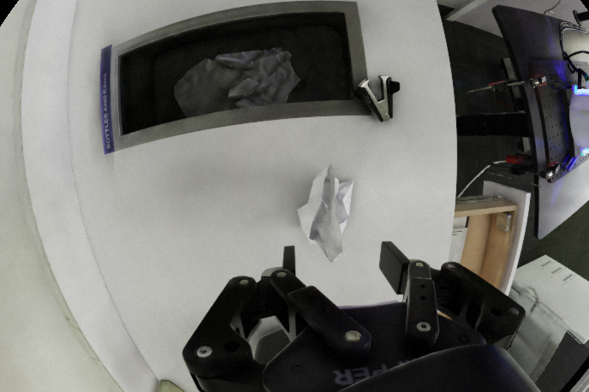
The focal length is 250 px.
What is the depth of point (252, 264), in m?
0.33
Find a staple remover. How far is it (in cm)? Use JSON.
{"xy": [380, 109], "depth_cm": 26.0}
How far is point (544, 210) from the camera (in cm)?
40.9
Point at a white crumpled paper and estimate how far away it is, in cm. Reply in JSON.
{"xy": [330, 217], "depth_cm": 24.9}
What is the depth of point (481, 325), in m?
0.08
